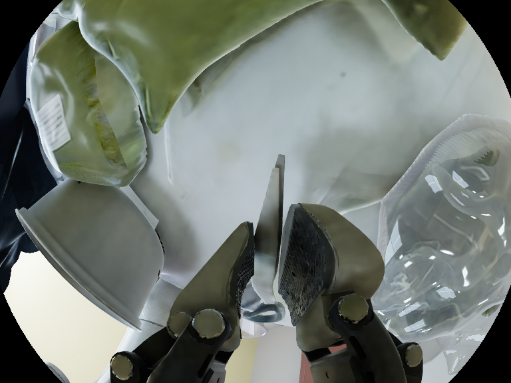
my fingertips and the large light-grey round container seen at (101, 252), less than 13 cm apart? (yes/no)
No
